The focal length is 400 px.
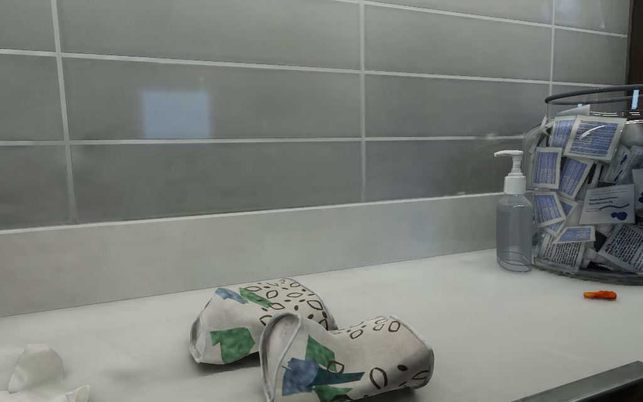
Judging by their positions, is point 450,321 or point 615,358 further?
point 450,321

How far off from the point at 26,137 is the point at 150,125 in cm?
13.6

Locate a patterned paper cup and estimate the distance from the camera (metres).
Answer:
(351, 359), 0.284 metres

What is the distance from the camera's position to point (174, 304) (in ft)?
1.57

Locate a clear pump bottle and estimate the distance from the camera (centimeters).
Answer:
[521,215], 55.6 centimeters

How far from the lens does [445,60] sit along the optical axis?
66.5 centimetres

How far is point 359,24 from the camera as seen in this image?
602 mm

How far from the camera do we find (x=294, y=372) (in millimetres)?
254

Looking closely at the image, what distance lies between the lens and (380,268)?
0.61m

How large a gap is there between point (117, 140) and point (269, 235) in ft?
0.76

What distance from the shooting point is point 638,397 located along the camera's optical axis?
29.9cm

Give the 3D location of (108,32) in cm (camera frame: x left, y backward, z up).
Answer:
(26.0, -48.2, 20.5)

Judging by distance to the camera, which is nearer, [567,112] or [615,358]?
[615,358]

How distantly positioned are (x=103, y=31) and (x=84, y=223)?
9.31 inches

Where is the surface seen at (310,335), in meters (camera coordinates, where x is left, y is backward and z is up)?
(0.008, -0.277, -0.094)

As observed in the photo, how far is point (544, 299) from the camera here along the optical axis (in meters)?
0.47

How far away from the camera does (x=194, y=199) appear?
0.54m

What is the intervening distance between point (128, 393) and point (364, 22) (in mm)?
560

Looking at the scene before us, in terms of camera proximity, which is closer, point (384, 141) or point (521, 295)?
point (521, 295)
